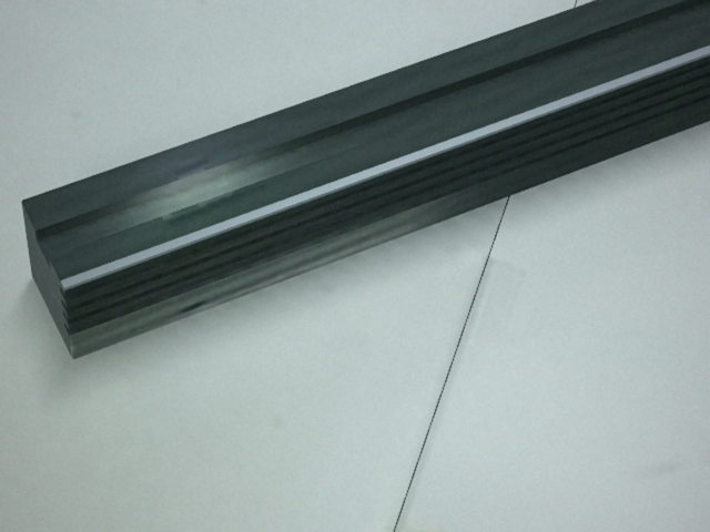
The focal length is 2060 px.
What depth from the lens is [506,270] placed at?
760 millimetres

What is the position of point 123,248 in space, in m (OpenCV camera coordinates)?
(-0.079, -0.006, 0.701)

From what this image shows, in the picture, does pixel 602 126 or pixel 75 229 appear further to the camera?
pixel 602 126

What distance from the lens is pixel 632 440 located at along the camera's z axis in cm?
72.1

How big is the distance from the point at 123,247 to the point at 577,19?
196 millimetres

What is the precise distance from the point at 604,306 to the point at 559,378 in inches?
1.43

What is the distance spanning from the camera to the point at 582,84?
75.3cm

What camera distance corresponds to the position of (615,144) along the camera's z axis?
2.576 ft

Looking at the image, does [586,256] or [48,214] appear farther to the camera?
[586,256]

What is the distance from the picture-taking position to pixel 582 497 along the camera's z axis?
0.707 meters

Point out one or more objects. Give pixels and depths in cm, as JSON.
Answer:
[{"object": "rail", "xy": [595, 89], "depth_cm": 75.1}]

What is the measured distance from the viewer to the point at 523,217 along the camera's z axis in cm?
77.4

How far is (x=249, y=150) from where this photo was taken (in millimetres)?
728

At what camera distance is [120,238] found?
70.3cm

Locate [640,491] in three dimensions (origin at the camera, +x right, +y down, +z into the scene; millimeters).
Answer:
(98, 78, 710)

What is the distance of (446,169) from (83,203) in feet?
0.434

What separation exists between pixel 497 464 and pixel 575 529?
35 millimetres
